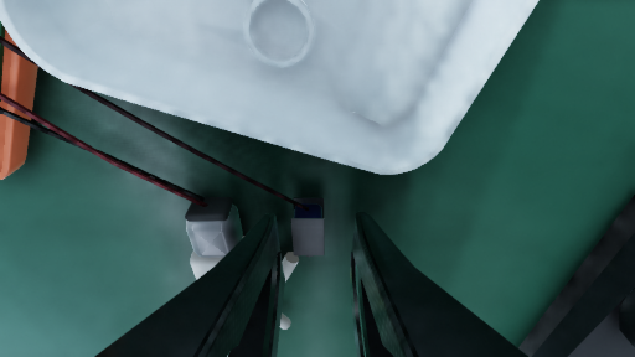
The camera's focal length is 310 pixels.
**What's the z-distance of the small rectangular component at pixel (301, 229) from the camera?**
3.7 inches

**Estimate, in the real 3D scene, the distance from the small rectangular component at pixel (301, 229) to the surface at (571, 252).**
4.0 inches

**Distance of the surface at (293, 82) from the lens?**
3.0 inches

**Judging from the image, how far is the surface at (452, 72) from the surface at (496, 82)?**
1.0 inches

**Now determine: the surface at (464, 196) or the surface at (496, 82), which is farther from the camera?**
The surface at (464, 196)

